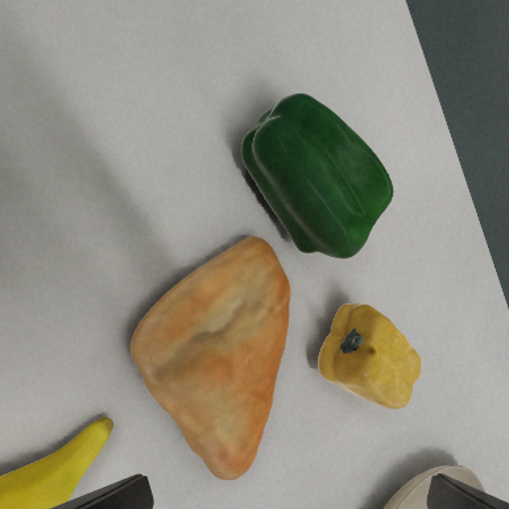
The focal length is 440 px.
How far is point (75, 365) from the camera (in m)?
0.227
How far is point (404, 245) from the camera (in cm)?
39.2
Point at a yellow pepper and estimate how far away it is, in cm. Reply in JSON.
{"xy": [384, 365], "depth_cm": 29.9}
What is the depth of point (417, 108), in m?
0.387
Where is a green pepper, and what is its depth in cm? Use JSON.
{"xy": [297, 181], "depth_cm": 23.8}
